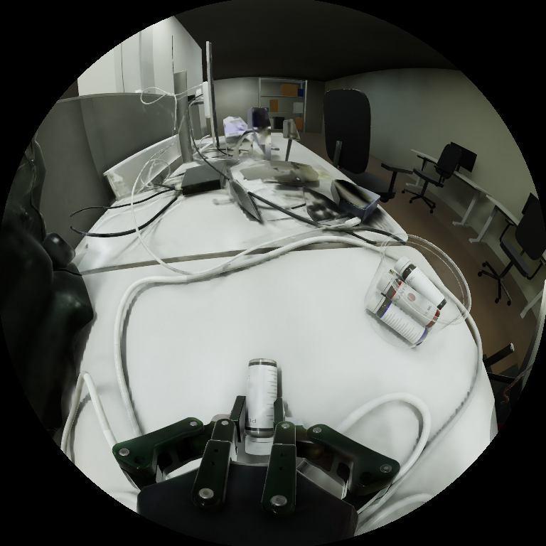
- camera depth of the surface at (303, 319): 0.19 meters
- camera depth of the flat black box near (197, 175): 0.44 meters
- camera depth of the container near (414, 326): 0.13 meters
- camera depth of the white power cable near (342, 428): 0.09 meters
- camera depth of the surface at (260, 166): 0.47 meters
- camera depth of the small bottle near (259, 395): 0.12 meters
